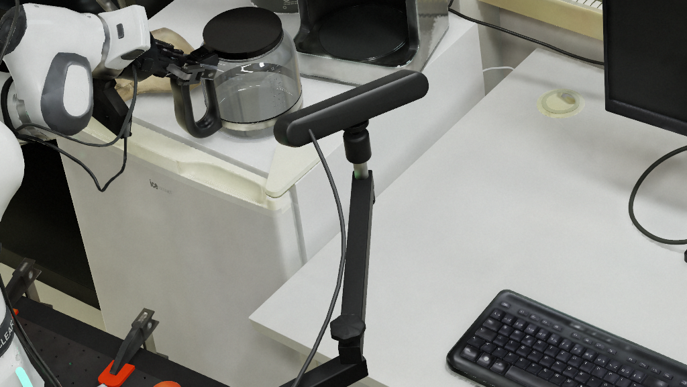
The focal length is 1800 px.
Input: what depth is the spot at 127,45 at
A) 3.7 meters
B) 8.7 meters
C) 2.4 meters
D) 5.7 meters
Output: C
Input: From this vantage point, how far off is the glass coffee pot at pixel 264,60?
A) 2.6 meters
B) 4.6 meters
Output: A
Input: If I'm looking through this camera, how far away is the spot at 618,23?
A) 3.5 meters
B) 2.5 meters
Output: B
